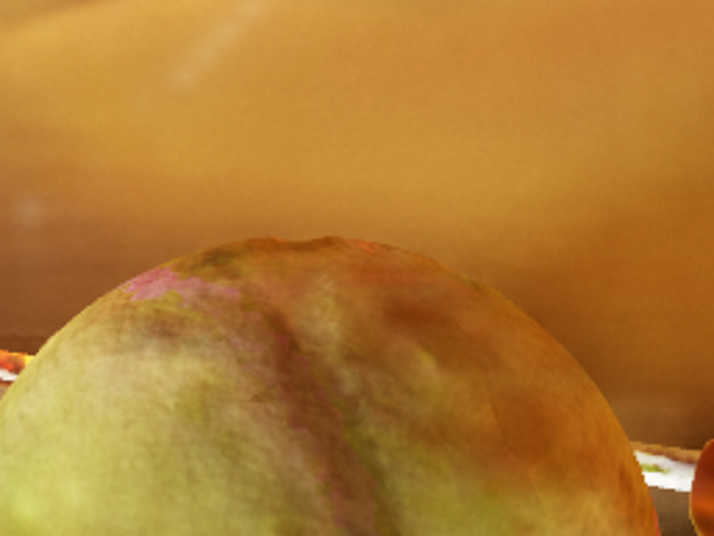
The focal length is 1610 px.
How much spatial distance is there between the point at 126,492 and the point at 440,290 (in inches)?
1.24

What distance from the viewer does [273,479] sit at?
0.115 meters

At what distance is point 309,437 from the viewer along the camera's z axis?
0.117 meters

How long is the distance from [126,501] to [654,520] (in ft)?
0.150

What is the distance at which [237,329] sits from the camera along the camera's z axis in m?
0.124

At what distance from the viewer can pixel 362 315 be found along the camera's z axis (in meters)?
0.125

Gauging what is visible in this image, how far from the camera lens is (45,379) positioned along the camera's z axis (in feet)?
0.425

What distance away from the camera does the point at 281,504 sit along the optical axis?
0.375 feet

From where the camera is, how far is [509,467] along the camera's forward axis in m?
0.120

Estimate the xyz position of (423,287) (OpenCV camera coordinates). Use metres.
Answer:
(0.005, 0.002, 0.131)

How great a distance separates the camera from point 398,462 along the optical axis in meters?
0.117

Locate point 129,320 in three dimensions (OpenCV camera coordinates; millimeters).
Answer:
(-18, 4, 129)

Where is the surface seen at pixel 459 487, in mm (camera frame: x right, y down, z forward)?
(7, 16, 117)

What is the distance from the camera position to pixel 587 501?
0.407 feet
